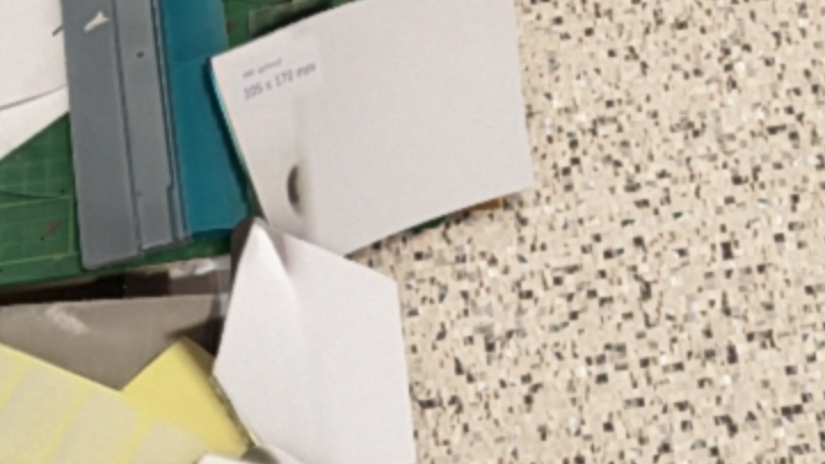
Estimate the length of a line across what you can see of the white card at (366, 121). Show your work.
Physical size ≈ 11.9 cm
Edges: (242, 166), (518, 67)
Apparent size = √((518 - 242)² + (166 - 67)²) = 293 px
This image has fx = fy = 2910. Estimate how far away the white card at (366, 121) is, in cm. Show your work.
Depth = focal length · physical size / apparent size = 2910 · 11.9 / 293 = 118.2 cm
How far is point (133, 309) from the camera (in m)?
1.176
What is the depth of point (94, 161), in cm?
121.9
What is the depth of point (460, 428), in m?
1.120
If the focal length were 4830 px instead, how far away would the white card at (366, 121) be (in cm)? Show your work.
Depth = focal length · physical size / apparent size = 4830 · 11.9 / 293 = 196.2 cm
